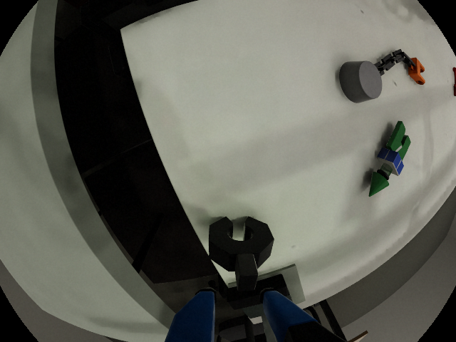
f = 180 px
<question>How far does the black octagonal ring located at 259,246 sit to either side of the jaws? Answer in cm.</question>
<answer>Right by 1.7 cm</answer>
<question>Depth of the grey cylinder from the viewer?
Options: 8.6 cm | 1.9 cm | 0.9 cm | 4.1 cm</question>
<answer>8.6 cm</answer>
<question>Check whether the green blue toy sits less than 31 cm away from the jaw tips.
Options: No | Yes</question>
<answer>Yes</answer>
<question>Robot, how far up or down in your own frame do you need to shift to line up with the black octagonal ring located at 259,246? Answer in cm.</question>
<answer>Up by 1.6 cm</answer>
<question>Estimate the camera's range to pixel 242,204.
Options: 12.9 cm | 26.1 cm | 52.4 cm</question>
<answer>12.9 cm</answer>
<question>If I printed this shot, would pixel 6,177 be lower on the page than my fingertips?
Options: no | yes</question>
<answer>no</answer>
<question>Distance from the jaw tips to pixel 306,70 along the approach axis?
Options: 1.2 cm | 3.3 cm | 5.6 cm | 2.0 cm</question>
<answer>3.3 cm</answer>
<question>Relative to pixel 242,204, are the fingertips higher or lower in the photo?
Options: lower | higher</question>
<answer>lower</answer>
